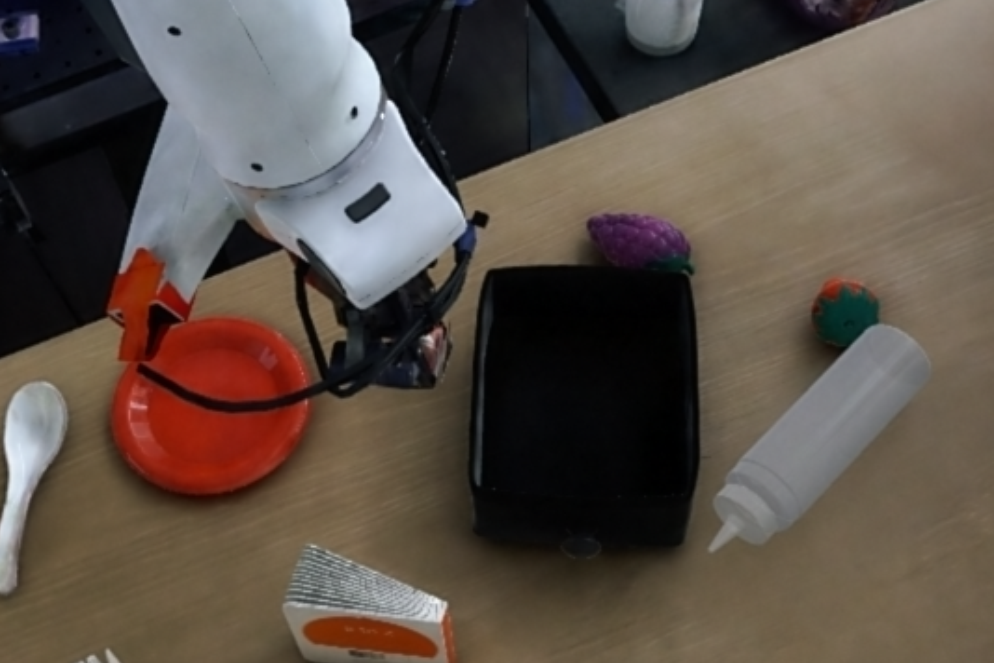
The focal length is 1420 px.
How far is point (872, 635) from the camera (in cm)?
86.0
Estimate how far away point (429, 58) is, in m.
2.051
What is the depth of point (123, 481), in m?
0.939
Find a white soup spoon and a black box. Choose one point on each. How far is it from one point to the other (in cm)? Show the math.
White soup spoon: at (47, 419), depth ~ 95.5 cm
Black box: at (566, 362), depth ~ 95.2 cm
Difference across the image ~ 35.2 cm
Depth difference = 95.5 - 95.2 = 0.3 cm
Total distance = sqrt(difference across the image**2 + depth difference**2) = sqrt(35.2**2 + 0.3**2) = 35.2 cm
